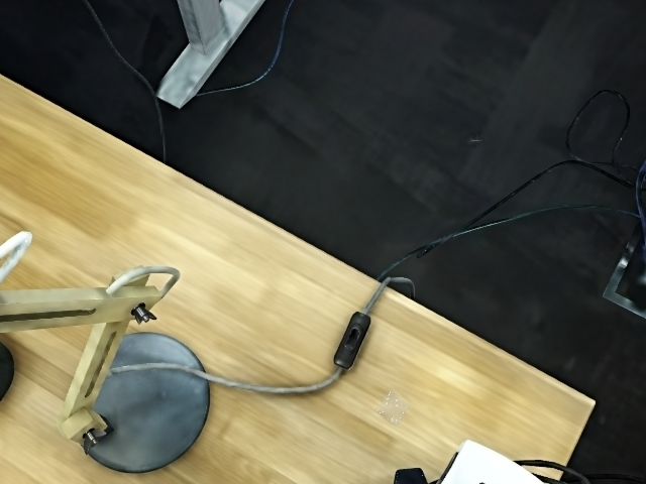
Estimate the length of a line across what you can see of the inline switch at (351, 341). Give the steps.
Actual size ≈ 6.4 cm
Endpoints: (340, 366), (364, 313)
Size in pixels = sqrt((364 - 340)^2 + (366 - 313)^2) = 58 px
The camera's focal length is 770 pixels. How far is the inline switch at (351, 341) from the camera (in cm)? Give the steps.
Depth = focal length * actual size / size in pixels = 770 * 6.4 / 58 = 85.0 cm
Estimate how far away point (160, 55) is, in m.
1.86
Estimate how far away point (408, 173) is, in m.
1.74
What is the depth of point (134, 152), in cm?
94.2
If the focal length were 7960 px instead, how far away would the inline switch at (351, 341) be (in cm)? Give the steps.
Depth = focal length * actual size / size in pixels = 7960 * 6.4 / 58 = 878.3 cm
